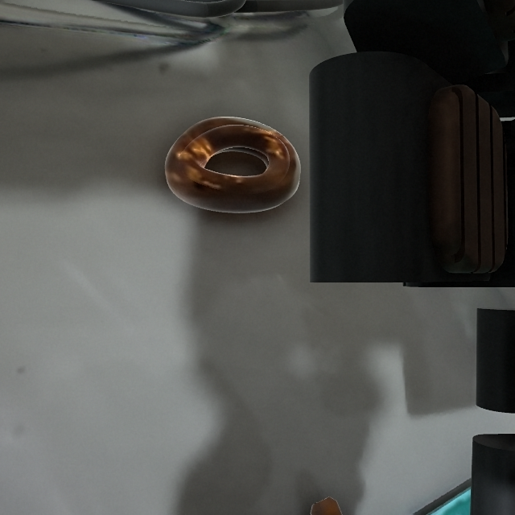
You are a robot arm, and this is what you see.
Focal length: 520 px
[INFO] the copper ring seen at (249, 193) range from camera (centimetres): 15.3
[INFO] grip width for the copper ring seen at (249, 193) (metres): 0.043
